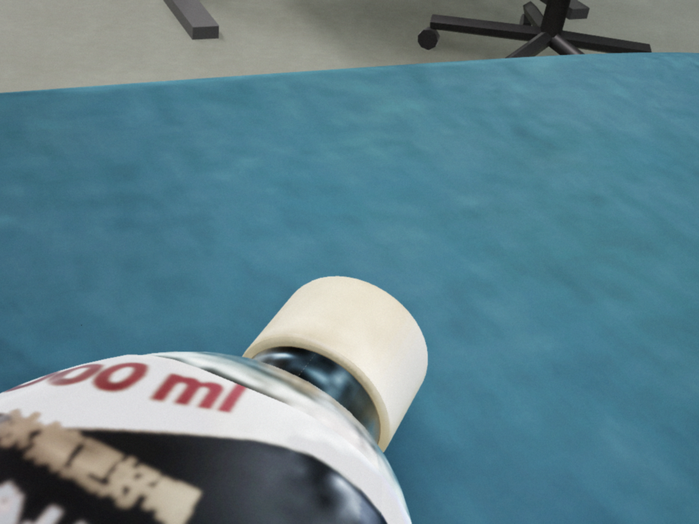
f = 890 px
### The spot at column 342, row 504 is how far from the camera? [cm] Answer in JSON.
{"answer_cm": 10.4}

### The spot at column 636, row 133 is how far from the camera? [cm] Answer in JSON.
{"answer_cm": 34.4}

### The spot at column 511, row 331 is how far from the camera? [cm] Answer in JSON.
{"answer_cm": 23.6}

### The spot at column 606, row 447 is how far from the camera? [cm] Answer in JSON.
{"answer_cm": 20.6}

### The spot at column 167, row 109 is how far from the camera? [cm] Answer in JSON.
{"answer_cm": 31.0}

